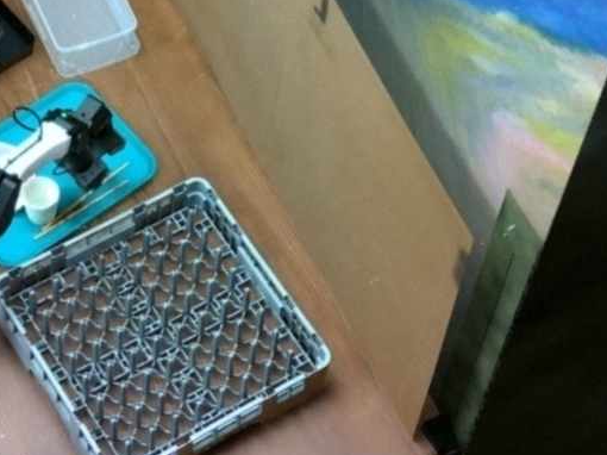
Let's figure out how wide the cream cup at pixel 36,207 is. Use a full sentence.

From the image, the width of the cream cup at pixel 36,207 is estimated at 0.07m.

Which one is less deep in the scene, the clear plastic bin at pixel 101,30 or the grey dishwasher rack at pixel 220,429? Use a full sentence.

Of the clear plastic bin at pixel 101,30 and the grey dishwasher rack at pixel 220,429, the lower depth value goes to the grey dishwasher rack.

